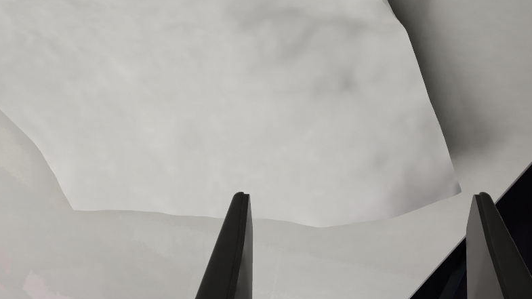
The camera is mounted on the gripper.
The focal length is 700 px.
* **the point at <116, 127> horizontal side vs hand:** left
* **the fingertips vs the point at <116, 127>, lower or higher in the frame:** lower
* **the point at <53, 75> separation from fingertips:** 14.9 cm
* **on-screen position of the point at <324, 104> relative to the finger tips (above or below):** above
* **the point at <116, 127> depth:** 26.2 cm
